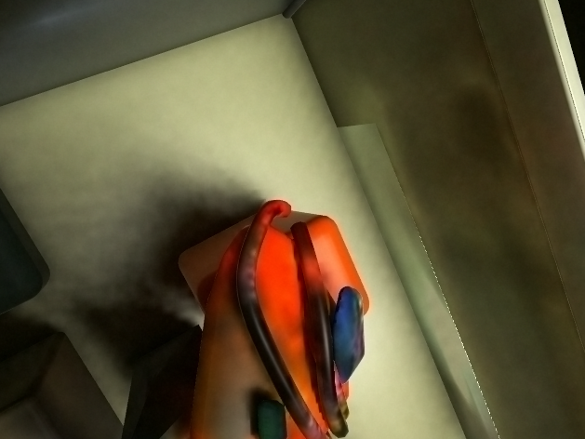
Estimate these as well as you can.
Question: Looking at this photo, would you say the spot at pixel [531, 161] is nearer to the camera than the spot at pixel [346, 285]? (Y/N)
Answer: Y

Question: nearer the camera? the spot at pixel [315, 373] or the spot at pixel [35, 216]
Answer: the spot at pixel [315, 373]

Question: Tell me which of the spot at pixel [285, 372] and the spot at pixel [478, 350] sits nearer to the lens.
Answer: the spot at pixel [285, 372]

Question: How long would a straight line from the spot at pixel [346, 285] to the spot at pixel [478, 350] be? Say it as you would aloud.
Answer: one hundred thirty-one millimetres

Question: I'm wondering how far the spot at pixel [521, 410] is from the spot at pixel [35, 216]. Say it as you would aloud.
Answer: three hundred eleven millimetres

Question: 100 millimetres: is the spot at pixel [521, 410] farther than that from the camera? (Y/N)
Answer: Y

